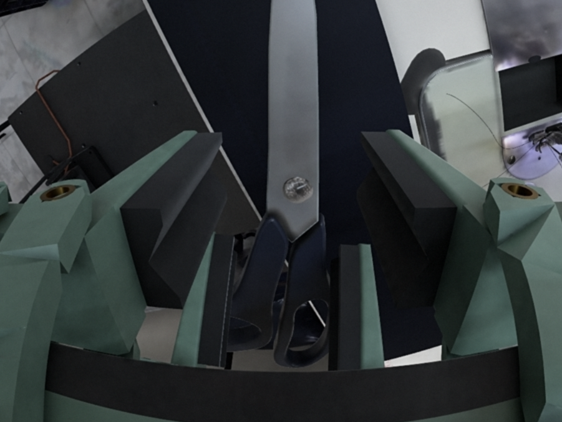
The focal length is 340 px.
Give me the range from the camera to the black handled scissors near (297,21).
Answer: about 8.7 centimeters
From where this photo was taken, how far away is pixel (450,278)?
Answer: about 5.2 centimeters
Which of pixel (323,239) and pixel (559,138) is the camera farther from?
Answer: pixel (559,138)
